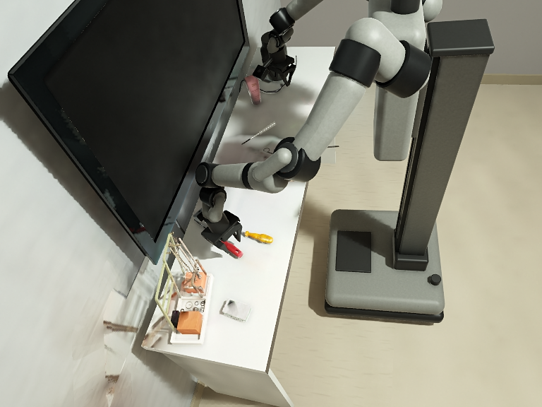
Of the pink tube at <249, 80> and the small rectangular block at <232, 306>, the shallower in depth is the small rectangular block.
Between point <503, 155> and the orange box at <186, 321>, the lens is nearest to the orange box at <186, 321>.
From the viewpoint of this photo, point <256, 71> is 1.36 m away.
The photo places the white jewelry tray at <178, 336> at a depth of 1.09 m.
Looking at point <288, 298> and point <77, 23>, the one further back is point <288, 298>.
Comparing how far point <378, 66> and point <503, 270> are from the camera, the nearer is point <378, 66>.
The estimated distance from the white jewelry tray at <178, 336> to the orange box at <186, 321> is 0.06 m.
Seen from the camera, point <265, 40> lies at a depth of 1.53 m.
